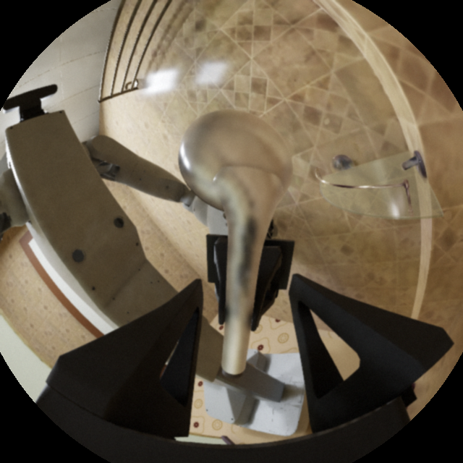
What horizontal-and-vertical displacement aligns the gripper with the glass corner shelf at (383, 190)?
Shift it 25.2 cm right and 3.8 cm up.
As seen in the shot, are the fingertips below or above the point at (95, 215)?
In the shot, the fingertips are below the point at (95, 215).
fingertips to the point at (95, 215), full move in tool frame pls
Go 28.7 cm left, 2.5 cm down and 21.2 cm forward.
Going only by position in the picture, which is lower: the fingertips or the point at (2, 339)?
The point at (2, 339) is lower in the picture.
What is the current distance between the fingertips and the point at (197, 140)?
Estimated at 9.4 cm.
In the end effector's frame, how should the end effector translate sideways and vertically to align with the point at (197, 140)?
The alignment correction needed for the point at (197, 140) in the gripper's frame is 3.0 cm left and 7.6 cm up.
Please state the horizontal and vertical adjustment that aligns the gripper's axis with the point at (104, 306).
27.9 cm left and 20.0 cm down.
